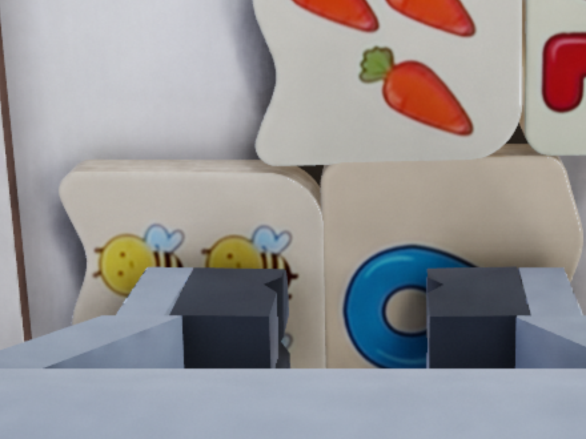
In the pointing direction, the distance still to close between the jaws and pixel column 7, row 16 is 0.6 cm.
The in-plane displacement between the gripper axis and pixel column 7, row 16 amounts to 3.8 cm to the left and 3.4 cm up.
